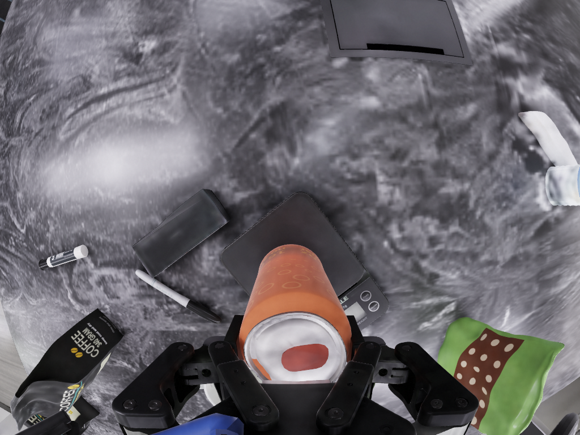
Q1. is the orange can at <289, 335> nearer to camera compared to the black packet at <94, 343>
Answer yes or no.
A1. Yes.

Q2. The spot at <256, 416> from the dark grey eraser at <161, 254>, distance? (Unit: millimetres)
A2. 280 millimetres.

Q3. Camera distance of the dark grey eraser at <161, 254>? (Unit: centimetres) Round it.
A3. 31 centimetres.

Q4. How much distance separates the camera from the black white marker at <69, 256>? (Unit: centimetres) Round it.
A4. 33 centimetres.

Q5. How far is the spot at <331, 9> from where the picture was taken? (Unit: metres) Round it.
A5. 0.31 metres.

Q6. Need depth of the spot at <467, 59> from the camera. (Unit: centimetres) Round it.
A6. 32 centimetres.

